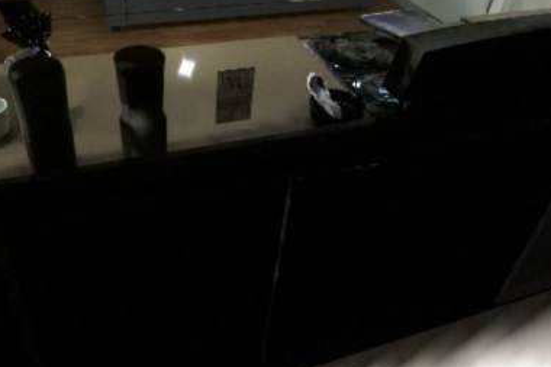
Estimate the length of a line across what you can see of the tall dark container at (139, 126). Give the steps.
Real size ~ 8.5 cm
Opposite edges: (120, 101), (163, 100)
Size in pixels = sqrt((163 - 120)**2 + (101 - 100)**2) = 43 px
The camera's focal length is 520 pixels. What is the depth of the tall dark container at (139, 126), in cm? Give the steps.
Depth = focal length * real size / size in pixels = 520 * 8.5 / 43 = 102.8 cm
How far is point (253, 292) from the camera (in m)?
1.430
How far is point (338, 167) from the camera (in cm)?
120.6
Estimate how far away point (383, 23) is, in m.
1.794
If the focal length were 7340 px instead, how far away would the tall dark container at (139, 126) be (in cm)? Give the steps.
Depth = focal length * real size / size in pixels = 7340 * 8.5 / 43 = 1450.9 cm
